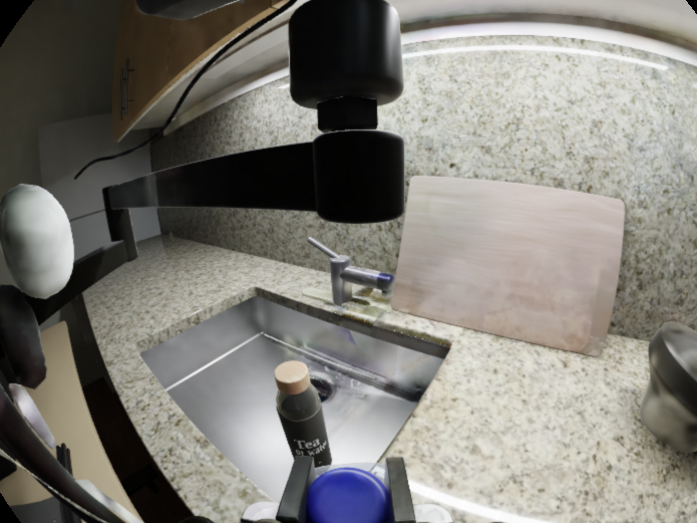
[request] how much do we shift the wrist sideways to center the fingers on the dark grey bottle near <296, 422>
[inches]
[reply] left: 3 inches
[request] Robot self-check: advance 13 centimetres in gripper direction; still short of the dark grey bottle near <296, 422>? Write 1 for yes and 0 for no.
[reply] 1
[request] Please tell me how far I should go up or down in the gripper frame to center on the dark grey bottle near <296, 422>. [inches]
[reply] down: 5 inches
